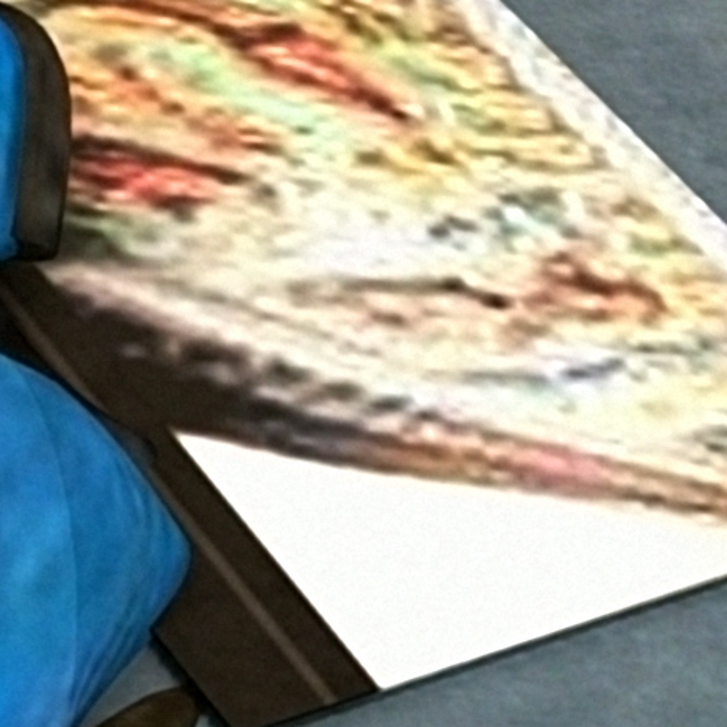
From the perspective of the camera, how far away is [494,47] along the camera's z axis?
0.409m

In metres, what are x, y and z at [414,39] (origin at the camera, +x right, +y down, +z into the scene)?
(0.006, -0.038, 0.406)

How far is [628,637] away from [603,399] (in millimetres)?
34

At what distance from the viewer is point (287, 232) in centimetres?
37.1

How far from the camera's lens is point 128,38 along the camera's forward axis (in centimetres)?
39.3

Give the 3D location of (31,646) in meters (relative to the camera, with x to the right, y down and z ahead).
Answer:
(-0.028, 0.024, 0.293)

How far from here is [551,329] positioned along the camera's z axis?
14.53 inches

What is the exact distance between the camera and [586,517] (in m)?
0.346

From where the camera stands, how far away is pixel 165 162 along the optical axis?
376 millimetres

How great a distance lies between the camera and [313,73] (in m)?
0.396

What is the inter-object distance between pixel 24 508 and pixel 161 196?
3.22 inches

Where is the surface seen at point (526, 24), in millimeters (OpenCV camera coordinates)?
(20, -41, 419)

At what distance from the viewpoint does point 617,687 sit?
33.2cm

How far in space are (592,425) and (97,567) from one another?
7.4cm

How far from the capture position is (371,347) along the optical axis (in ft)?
1.179

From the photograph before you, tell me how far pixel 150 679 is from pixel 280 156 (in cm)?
8.3
